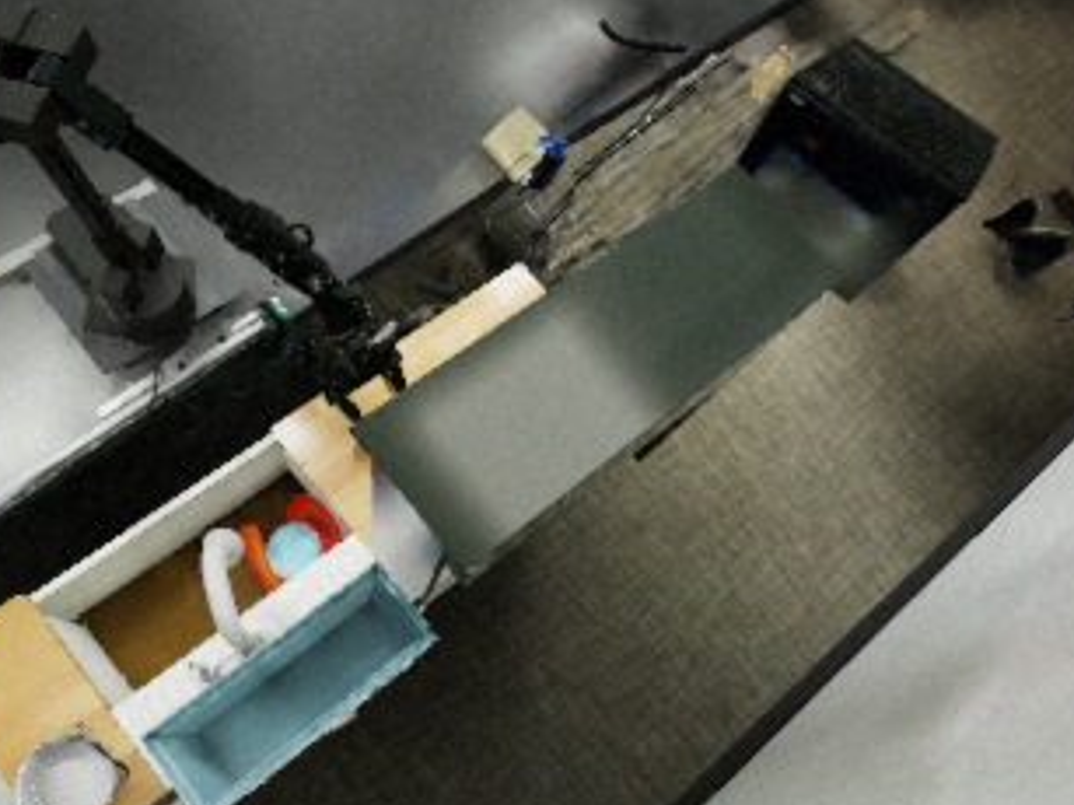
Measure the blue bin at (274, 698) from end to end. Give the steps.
Physical size ≈ 26.2 cm
Endpoints: (168, 783), (410, 602)
Size in the image = √((410 - 168)² + (783 - 602)²) = 302 px
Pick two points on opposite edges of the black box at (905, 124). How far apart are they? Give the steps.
Physical size ≈ 37.2 cm
Endpoints: (815, 59), (981, 178)
Size in the image = √((981 - 815)² + (178 - 59)²) = 204 px
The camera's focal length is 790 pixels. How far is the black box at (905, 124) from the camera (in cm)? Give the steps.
Depth = focal length × physical size / size in the image = 790 × 37.2 / 204 = 144.1 cm
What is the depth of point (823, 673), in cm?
150.0
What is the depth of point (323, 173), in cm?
106.5
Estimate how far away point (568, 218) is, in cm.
172.5
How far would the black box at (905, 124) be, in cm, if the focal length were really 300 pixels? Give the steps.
Depth = focal length × physical size / size in the image = 300 × 37.2 / 204 = 54.7 cm
